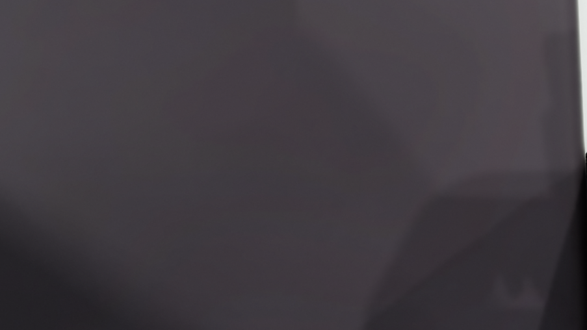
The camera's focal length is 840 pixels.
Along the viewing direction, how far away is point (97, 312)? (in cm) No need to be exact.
Approx. 10 cm.

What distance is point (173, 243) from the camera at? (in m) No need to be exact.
Approx. 0.10 m.

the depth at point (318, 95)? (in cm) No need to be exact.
Approx. 10 cm.

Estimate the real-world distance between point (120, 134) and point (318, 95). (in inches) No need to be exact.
Approx. 1 in.

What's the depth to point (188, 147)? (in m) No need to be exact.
Approx. 0.10 m.

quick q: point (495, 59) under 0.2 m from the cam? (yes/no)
Yes.

